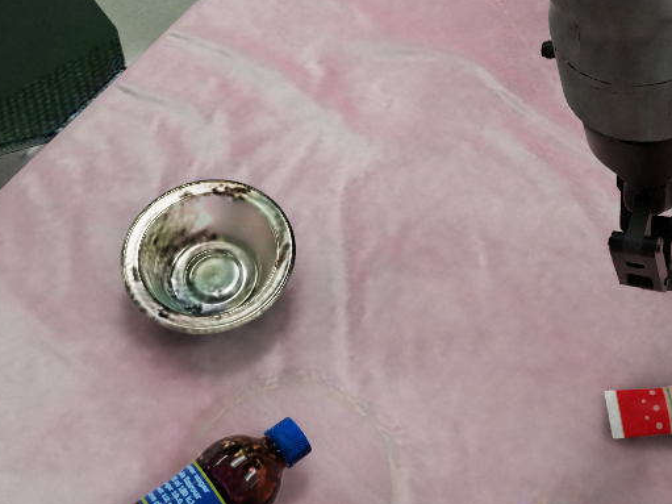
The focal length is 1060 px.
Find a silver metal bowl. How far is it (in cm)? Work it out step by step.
Location: (193, 234)
Edges: (148, 317), (268, 196)
Apparent span = √((268 − 148)² + (317 − 196)²) = 170 px
Actual span ≈ 13.1 cm
Depth = focal length × actual span / apparent span = 1060 × 13.1 / 170 = 81.7 cm
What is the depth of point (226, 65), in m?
0.937
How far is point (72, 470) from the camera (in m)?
0.758
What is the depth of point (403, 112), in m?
0.893
